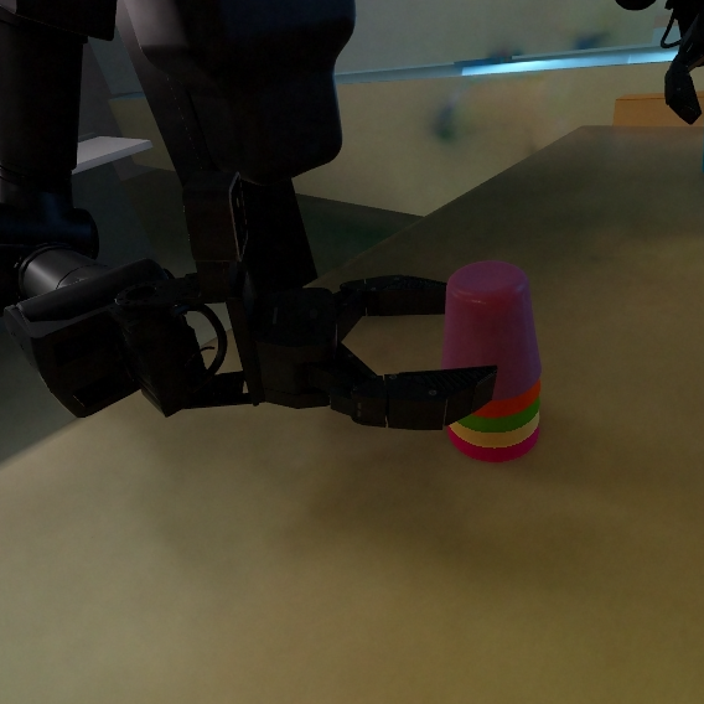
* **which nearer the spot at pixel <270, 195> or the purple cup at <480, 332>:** purple cup at <480, 332>
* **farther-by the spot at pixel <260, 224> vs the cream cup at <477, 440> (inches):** 19.3
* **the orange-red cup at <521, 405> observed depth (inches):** 13.9
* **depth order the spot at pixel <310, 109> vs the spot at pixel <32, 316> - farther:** spot at pixel <310, 109>
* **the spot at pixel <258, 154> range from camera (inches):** 25.2
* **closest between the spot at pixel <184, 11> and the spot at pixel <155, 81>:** spot at pixel <184, 11>
